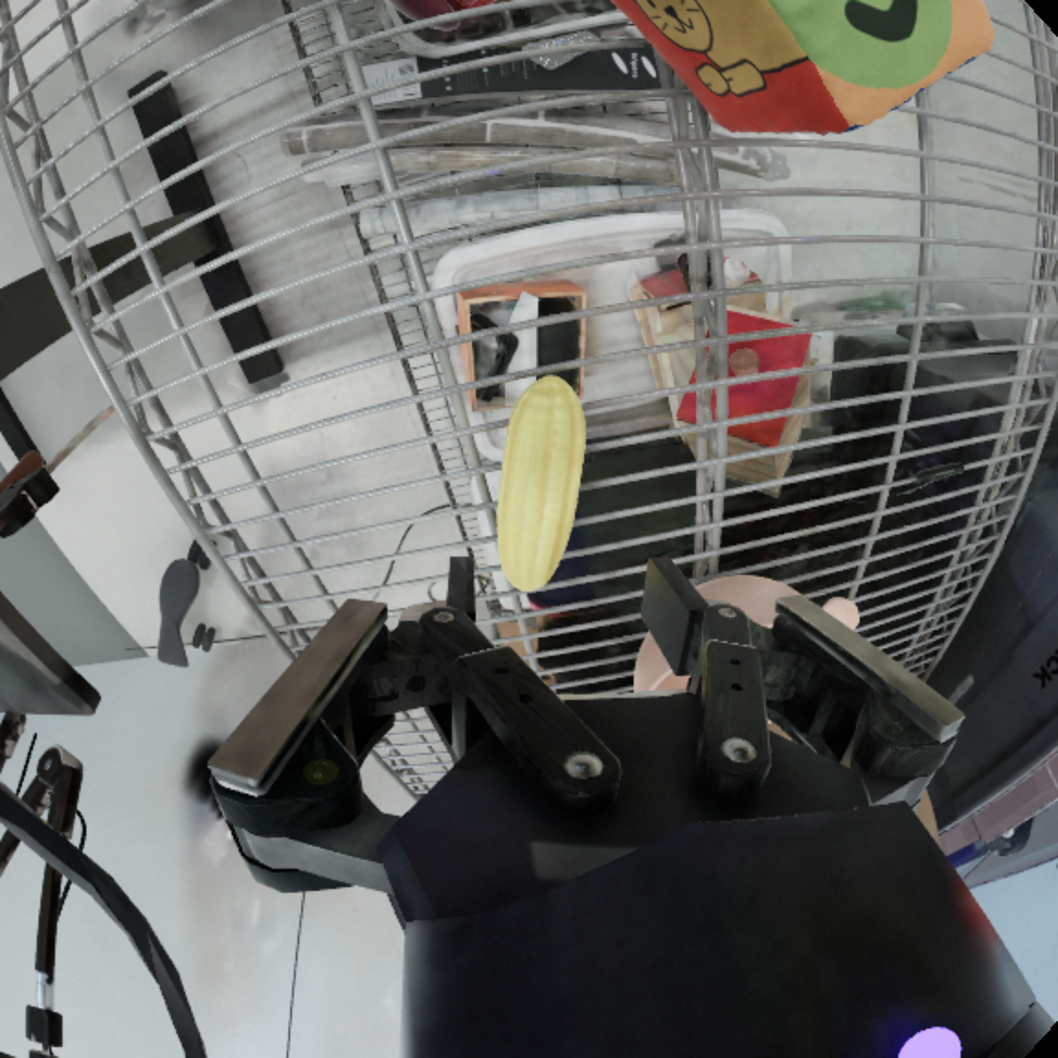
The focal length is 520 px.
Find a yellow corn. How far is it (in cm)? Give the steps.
Position in the image: (533, 478)
Opposite edges: (501, 478), (578, 488)
Size in pixels = √((578 - 501)² + (488 - 478)²) = 78 px
True size ≈ 3.1 cm
Distance = focal length · true size / size in pixels = 520 · 3.1 / 78 = 20.7 cm
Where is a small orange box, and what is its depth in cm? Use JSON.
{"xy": [574, 289], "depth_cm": 52.1}
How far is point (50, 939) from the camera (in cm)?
19.2
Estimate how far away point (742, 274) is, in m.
0.452
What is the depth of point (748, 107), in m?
0.101
